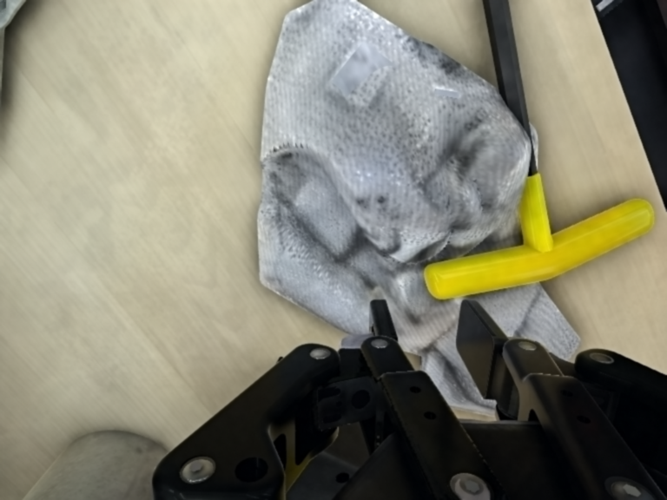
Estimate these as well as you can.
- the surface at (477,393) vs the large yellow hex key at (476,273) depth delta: 0.04 meters
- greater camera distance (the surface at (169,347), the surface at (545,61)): the surface at (169,347)
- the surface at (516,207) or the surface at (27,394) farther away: the surface at (27,394)
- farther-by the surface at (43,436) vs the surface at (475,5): 0.09 meters
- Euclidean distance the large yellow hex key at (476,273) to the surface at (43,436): 0.33 meters
